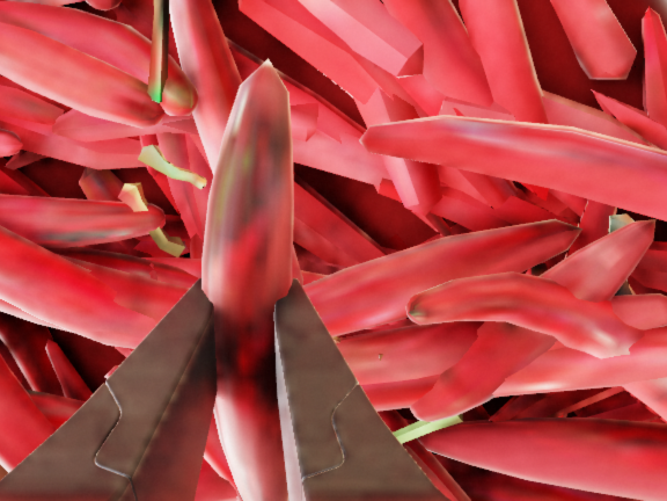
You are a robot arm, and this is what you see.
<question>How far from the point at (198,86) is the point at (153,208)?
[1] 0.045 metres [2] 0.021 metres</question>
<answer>[1]</answer>
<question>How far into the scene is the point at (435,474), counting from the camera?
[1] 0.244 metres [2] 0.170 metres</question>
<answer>[2]</answer>
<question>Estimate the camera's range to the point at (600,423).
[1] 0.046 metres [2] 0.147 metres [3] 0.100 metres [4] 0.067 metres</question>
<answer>[2]</answer>
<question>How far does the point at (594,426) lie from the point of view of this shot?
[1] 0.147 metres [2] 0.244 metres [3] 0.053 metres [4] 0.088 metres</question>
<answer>[1]</answer>
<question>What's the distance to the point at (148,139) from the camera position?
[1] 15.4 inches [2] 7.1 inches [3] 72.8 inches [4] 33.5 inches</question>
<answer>[2]</answer>
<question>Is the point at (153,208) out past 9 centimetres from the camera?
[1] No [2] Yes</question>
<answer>[2]</answer>
